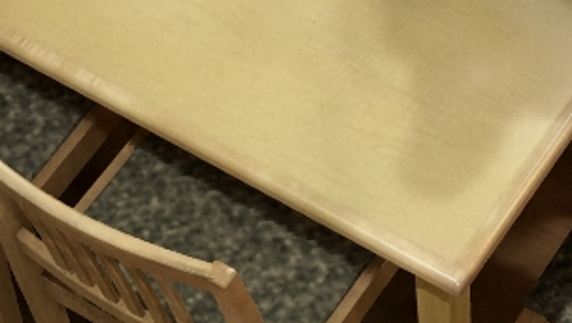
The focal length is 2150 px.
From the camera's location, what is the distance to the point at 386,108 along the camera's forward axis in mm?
2921

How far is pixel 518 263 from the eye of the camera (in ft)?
11.969

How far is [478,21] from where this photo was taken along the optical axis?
298.6 centimetres

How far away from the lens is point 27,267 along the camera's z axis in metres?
3.190

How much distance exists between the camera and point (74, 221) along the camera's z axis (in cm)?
273.6

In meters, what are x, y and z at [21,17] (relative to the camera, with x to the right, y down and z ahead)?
(-0.373, -0.203, 3.057)

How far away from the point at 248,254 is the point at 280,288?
0.253 ft

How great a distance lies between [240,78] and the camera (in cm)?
296.8

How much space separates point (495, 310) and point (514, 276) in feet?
0.239

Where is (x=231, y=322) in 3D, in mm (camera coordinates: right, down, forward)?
(-71, 209, 2806)

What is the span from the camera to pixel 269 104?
9.648 ft

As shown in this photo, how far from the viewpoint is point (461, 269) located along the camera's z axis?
2777 mm

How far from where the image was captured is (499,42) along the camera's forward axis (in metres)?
2.964

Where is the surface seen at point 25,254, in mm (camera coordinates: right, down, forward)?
(-380, 135, 3166)

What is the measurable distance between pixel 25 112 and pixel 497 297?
0.855 m

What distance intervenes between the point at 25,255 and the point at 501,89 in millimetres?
755
